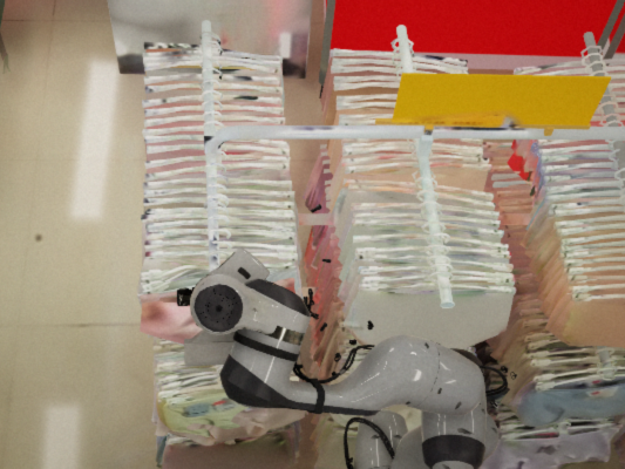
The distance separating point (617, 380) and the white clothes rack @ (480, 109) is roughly 0.75 m.
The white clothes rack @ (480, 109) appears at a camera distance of 1.85 m.
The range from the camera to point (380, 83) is 2.10 m.
